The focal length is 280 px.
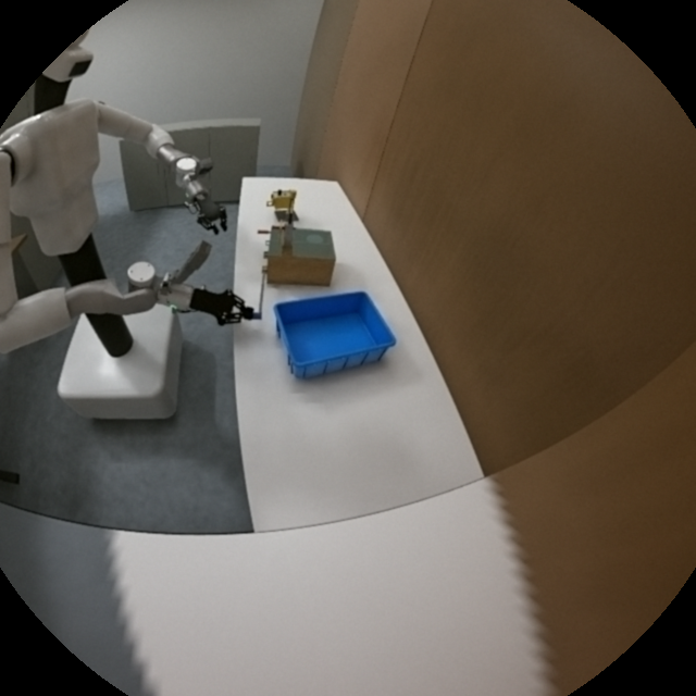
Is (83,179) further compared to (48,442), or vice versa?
(48,442)

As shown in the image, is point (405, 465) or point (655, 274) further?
point (405, 465)

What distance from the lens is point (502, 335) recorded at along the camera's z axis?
49.1 centimetres

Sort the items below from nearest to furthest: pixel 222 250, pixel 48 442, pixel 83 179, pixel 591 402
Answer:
pixel 591 402, pixel 83 179, pixel 48 442, pixel 222 250

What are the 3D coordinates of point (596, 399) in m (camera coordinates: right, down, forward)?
(0.370, 0.077, 0.303)

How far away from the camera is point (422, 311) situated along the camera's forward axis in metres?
0.755

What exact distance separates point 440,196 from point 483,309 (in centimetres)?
31.1

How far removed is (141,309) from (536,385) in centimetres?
76.7

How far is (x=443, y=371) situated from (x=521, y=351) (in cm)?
25.3

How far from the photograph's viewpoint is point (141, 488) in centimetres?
81.2

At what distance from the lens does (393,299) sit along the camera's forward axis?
32.39 inches

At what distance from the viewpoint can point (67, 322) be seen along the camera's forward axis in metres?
0.353

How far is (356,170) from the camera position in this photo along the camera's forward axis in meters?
1.094

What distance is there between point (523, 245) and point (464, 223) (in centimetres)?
17.4

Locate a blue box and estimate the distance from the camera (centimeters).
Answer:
(350, 322), 72.3 centimeters

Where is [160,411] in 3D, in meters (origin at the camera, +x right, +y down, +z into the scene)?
(-0.728, 0.247, 0.915)

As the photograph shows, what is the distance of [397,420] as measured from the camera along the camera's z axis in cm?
58.6

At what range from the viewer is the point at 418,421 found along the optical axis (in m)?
0.595
